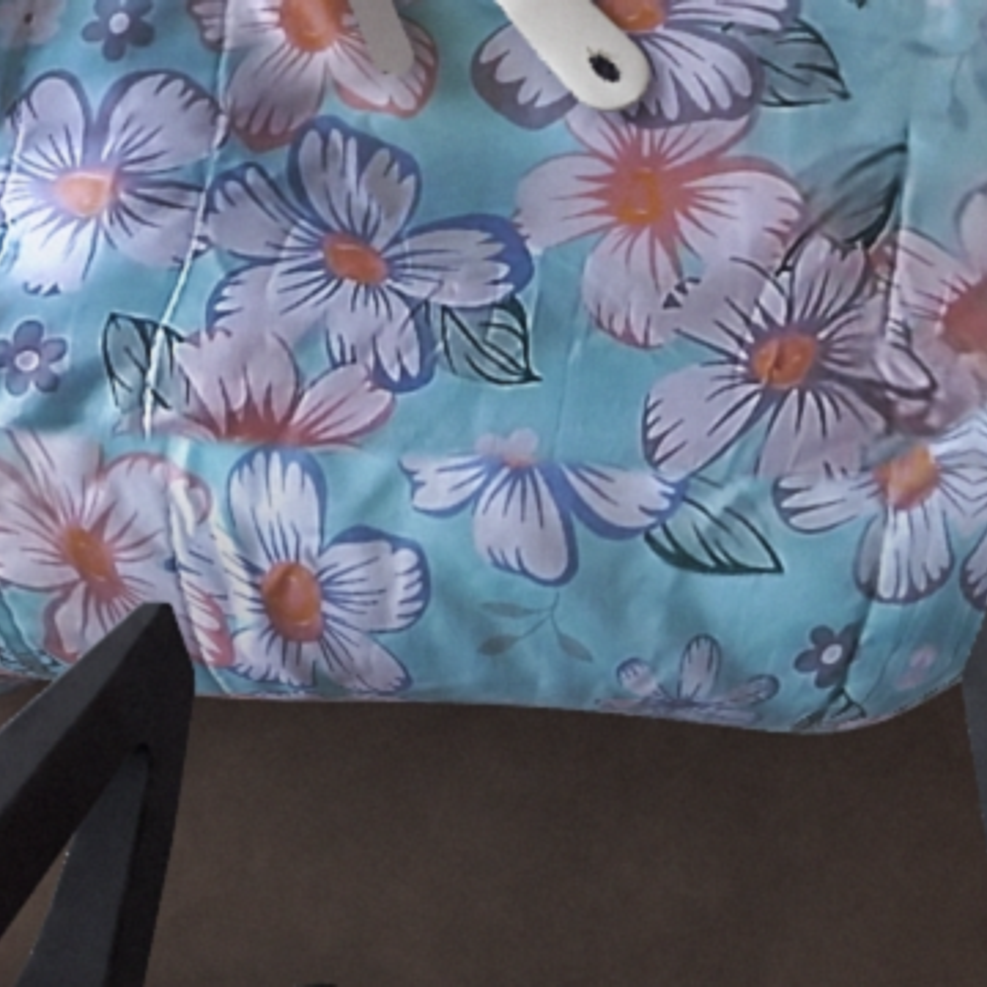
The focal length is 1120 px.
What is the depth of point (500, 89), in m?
0.297
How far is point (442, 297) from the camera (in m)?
0.283
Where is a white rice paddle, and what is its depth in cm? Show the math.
Position in the image: (555, 20)
Endpoints: (549, 68), (604, 13)
Size in the image = √((604 − 549)² + (68 − 13)²) = 78 px
Real size ≈ 2.1 cm
Depth = focal length × real size / size in the image = 1120 × 2.1 / 78 = 30.2 cm
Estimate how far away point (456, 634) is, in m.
0.303
